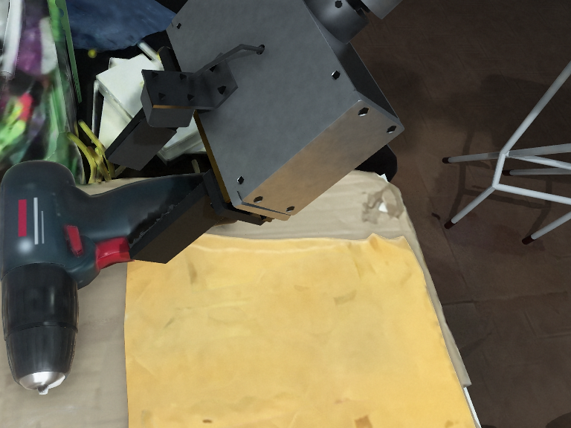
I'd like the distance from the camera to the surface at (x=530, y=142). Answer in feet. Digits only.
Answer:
6
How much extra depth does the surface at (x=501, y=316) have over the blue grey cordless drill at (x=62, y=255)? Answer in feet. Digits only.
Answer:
4
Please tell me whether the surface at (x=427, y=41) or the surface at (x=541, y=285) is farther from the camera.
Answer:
surface at (x=427, y=41)
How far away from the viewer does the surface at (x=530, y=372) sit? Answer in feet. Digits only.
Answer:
4
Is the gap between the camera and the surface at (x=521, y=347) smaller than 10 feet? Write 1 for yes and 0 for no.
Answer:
1
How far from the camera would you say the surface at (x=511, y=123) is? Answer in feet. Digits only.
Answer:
6
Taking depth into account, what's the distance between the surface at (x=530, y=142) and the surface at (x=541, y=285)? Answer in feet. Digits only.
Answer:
2
